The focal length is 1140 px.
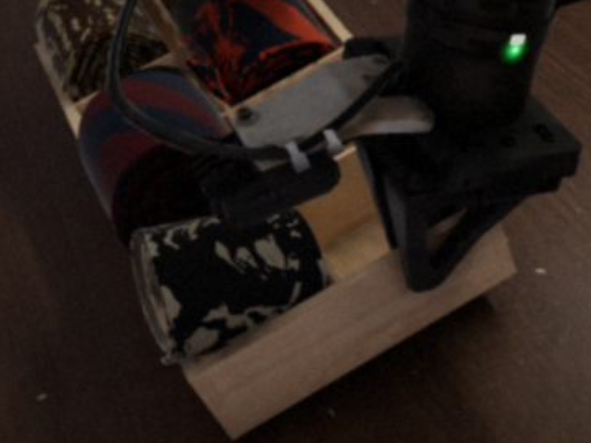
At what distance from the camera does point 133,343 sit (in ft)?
2.03

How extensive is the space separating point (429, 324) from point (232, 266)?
0.10 metres

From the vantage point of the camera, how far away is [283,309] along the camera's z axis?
0.52 metres

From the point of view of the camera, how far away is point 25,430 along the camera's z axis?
594mm

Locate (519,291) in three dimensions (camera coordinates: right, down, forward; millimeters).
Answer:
(115, 36, 575)

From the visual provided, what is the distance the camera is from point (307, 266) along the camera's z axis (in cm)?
52.1

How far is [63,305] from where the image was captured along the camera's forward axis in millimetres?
656

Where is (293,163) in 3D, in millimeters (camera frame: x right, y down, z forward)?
(-1, -22, 427)

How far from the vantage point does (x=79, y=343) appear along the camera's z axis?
63.0 centimetres

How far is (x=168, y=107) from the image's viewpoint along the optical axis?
563 mm

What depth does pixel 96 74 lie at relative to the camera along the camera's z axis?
68.2 centimetres

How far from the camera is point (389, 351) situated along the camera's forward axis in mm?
569

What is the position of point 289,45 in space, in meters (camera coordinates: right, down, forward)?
(-0.003, -0.094, 0.614)

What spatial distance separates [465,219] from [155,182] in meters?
0.15
